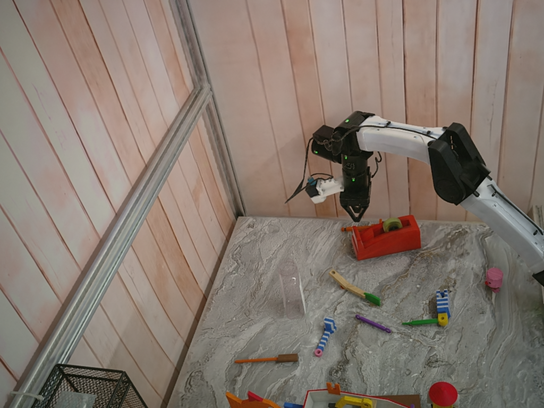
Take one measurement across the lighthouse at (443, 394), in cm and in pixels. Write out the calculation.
Real size ≈ 4.6 cm
Edges: (427, 394), (458, 394)
Size in pixels = 458 - 427 = 31 px
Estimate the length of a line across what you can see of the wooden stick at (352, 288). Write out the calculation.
Real size ≈ 13.2 cm
Edges: (328, 273), (379, 305)
Size in pixels = √((379 - 328)² + (305 - 273)²) = 60 px
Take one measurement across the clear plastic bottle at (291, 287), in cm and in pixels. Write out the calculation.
Real size ≈ 4.4 cm
Edges: (281, 290), (301, 286)
Size in pixels = √((301 - 281)² + (290 - 286)²) = 20 px
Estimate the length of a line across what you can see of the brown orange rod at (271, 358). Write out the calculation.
Real size ≈ 13.5 cm
Edges: (234, 361), (298, 357)
Size in pixels = √((298 - 234)² + (361 - 357)²) = 64 px
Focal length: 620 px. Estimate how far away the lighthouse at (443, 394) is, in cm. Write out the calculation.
Depth = focal length × real size / size in pixels = 620 × 4.6 / 31 = 92.0 cm
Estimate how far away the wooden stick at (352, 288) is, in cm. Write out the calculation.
Depth = focal length × real size / size in pixels = 620 × 13.2 / 60 = 136.4 cm
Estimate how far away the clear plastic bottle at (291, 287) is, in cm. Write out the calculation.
Depth = focal length × real size / size in pixels = 620 × 4.4 / 20 = 136.4 cm
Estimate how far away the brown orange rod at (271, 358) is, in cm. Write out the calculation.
Depth = focal length × real size / size in pixels = 620 × 13.5 / 64 = 130.8 cm
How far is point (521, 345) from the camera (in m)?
1.197
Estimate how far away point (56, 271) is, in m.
0.960
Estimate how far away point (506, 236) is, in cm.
117.2
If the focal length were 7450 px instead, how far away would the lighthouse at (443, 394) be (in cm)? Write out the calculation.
Depth = focal length × real size / size in pixels = 7450 × 4.6 / 31 = 1105.5 cm
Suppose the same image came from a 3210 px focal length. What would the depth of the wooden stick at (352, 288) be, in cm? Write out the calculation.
Depth = focal length × real size / size in pixels = 3210 × 13.2 / 60 = 706.2 cm
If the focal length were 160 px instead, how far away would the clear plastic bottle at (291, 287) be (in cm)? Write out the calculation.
Depth = focal length × real size / size in pixels = 160 × 4.4 / 20 = 35.2 cm
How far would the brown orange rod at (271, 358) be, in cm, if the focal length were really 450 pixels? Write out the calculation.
Depth = focal length × real size / size in pixels = 450 × 13.5 / 64 = 94.9 cm
